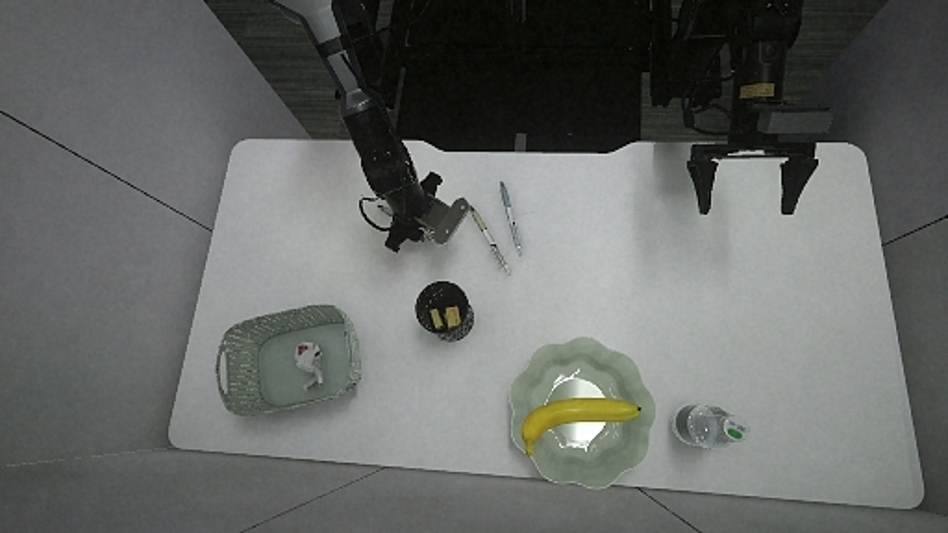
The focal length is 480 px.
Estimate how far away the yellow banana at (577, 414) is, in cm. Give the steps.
Real span ≈ 16.3 cm
Edge pixels: (522, 435), (621, 399)
Span in the image = √((621 − 522)² + (435 − 399)²) = 105 px
Depth = focal length × real span ÷ span in the image = 480 × 16.3 ÷ 105 = 74.5 cm
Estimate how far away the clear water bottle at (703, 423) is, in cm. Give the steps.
Real span ≈ 5.7 cm
Edge pixels: (703, 403), (703, 447)
Span in the image = 447 − 403 = 44 px
Depth = focal length × real span ÷ span in the image = 480 × 5.7 ÷ 44 = 62.2 cm
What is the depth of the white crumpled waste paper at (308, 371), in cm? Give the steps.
Real span ≈ 8.0 cm
Edge pixels: (308, 342), (308, 390)
Span in the image = 390 − 342 = 48 px
Depth = focal length × real span ÷ span in the image = 480 × 8.0 ÷ 48 = 80.0 cm
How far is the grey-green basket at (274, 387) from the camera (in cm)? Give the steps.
Real span ≈ 16.7 cm
Edge pixels: (276, 312), (297, 406)
Span in the image = √((297 − 276)² + (406 − 312)²) = 96 px
Depth = focal length × real span ÷ span in the image = 480 × 16.7 ÷ 96 = 83.5 cm
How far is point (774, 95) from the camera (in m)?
0.589
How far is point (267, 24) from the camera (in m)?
2.028
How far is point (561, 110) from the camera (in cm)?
97.0
